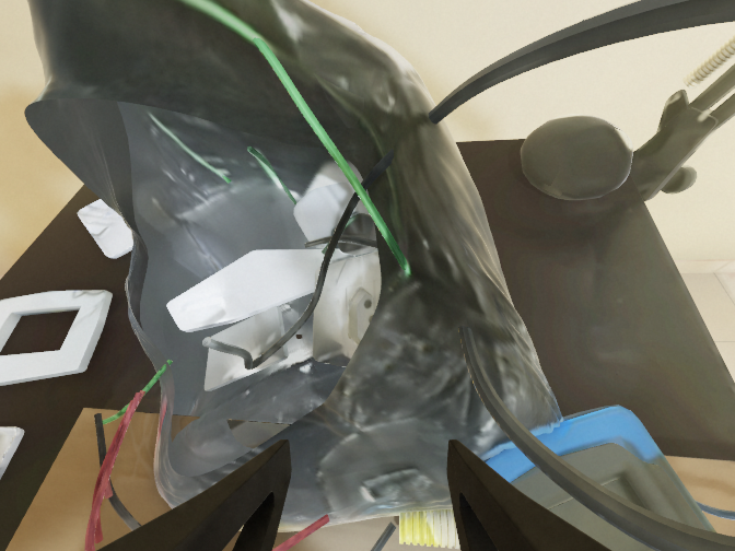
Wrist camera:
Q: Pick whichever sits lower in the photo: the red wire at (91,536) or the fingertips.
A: The red wire at (91,536)
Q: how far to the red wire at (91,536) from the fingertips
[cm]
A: 14.0 cm
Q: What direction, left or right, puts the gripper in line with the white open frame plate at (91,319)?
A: Left
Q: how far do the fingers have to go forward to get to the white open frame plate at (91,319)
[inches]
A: 5.9 in
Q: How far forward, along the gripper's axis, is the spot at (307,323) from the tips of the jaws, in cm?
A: 13.6 cm
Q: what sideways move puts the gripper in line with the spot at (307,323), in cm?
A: Left 5.6 cm
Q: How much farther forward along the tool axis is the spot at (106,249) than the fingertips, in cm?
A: 21.2 cm
